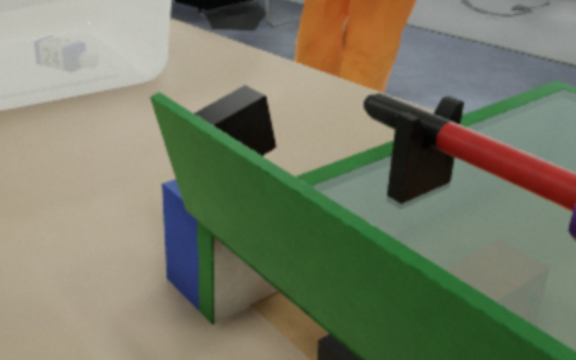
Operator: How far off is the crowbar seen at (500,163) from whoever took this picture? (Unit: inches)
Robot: About 9.3 inches.
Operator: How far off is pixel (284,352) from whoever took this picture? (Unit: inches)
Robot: About 10.4 inches.
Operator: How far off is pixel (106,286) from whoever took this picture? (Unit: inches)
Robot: About 11.5 inches.
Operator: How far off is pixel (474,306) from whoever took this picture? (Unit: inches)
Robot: About 5.3 inches.
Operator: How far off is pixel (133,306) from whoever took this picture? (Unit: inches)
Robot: About 11.1 inches.
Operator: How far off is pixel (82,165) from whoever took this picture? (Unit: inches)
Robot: About 15.1 inches.
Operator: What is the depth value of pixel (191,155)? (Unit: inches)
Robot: It's 8.5 inches away.
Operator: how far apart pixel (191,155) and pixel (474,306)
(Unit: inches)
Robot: Roughly 4.4 inches.
